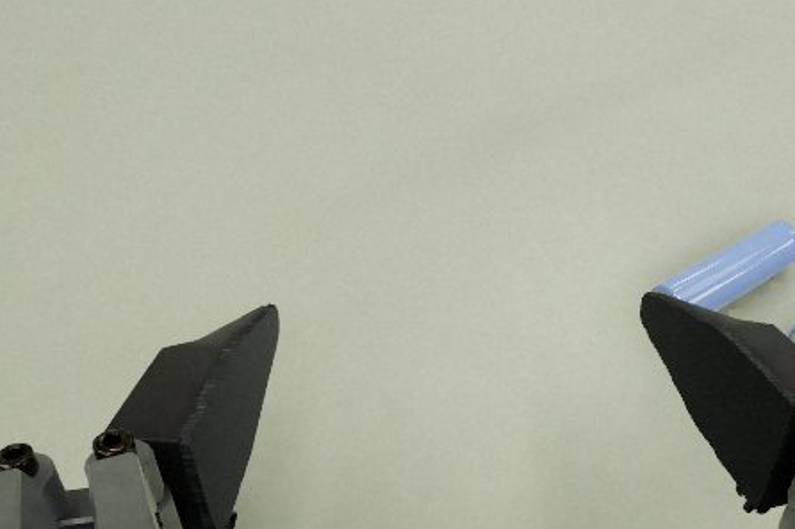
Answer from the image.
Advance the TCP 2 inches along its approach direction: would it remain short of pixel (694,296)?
nope
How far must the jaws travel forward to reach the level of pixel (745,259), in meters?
0.045 meters
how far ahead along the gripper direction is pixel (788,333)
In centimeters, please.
3.6 centimeters
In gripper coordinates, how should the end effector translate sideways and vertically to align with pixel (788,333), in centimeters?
right by 12.7 centimeters, down by 3.0 centimeters
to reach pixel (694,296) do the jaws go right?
yep
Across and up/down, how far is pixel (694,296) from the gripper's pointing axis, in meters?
right by 0.082 meters, down by 0.015 meters
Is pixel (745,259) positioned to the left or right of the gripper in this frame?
right
